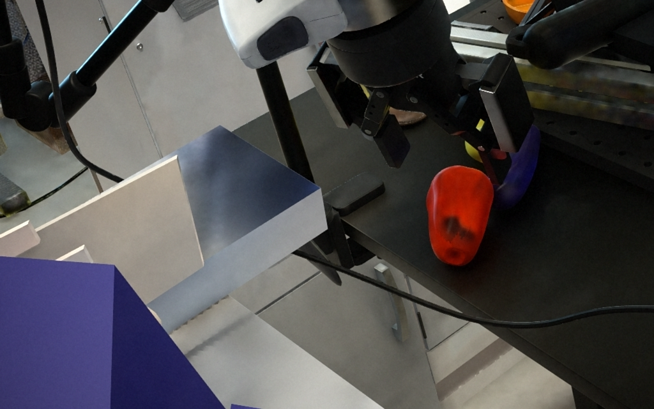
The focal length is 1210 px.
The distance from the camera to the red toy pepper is 0.824 m.
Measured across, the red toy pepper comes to 0.044 m.
